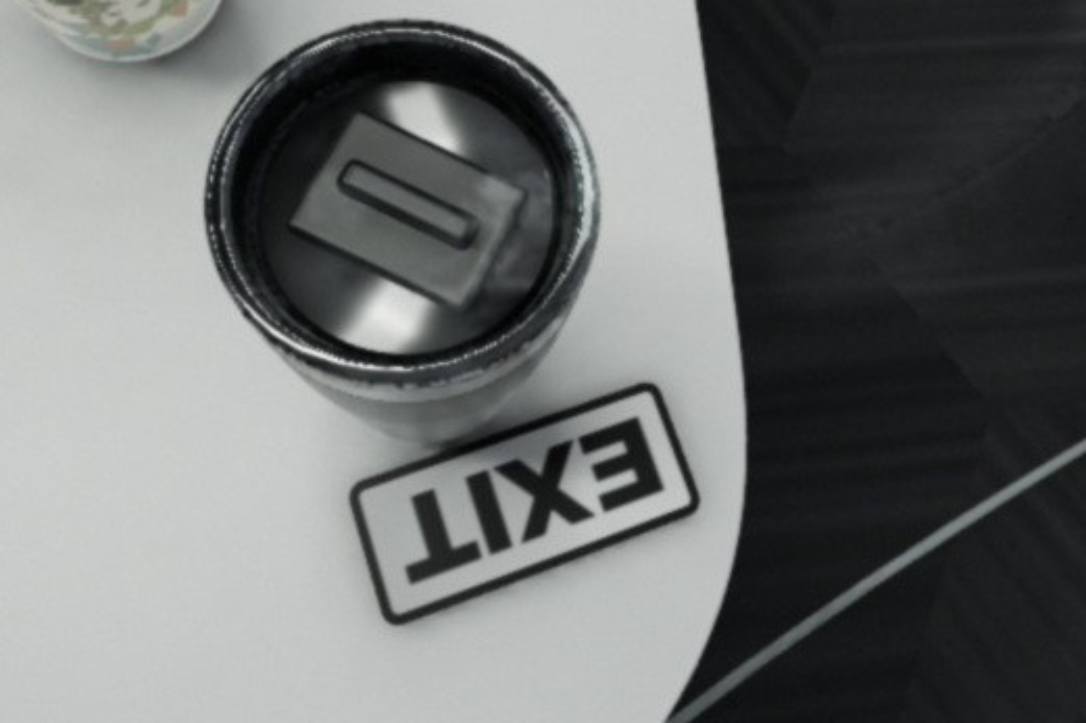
The real-world length of the sticker card comes to approximately 10.0 cm.
The true width of the sticker card is 4.3 cm.
The distance between the lens and the black tumbler at (432, 403) is 19.2 cm.
From the image, the width of the black tumbler lid is estimated at 7.0 cm.
As the crow flies, the sticker card at (561, 461) to the black tumbler lid at (351, 176) is 15.0 cm.
